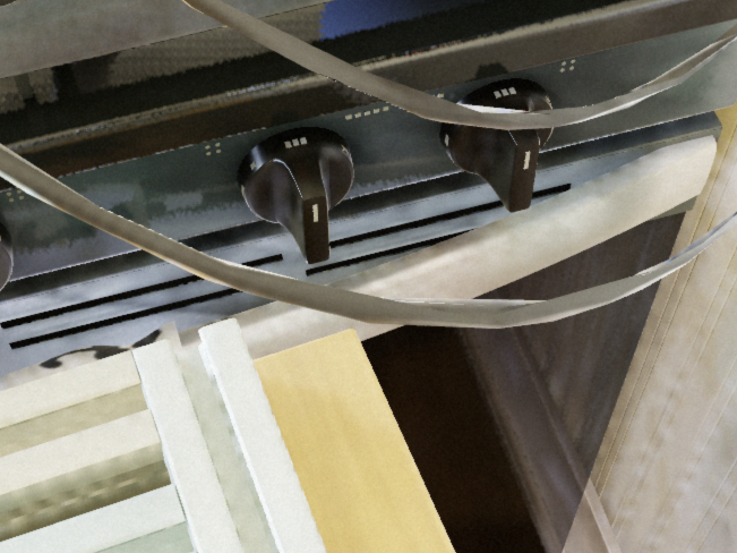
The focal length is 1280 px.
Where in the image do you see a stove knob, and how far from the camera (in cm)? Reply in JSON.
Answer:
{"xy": [284, 175], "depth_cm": 54.5}

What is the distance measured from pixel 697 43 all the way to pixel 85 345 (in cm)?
32.9

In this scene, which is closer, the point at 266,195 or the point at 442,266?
the point at 266,195

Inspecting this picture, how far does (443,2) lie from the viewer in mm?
536

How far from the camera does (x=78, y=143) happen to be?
0.501m

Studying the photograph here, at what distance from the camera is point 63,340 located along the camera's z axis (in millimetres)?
633

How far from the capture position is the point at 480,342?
77.0 centimetres

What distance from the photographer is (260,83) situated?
51.1 cm

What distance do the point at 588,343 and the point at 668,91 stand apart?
0.792 ft

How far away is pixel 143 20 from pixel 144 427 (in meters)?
0.164

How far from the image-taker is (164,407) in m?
0.417

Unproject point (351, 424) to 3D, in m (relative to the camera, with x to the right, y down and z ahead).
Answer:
(-0.006, 0.053, 0.457)

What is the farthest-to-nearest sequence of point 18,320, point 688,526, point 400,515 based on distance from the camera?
point 688,526 > point 18,320 > point 400,515

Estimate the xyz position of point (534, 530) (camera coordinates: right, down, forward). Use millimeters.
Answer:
(138, 211, 1076)

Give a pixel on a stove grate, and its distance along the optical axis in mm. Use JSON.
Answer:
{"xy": [122, 16], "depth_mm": 483}

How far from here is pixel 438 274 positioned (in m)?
0.613

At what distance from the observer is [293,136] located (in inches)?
21.61

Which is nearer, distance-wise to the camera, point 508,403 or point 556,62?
point 556,62

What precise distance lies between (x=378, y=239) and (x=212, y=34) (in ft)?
0.523
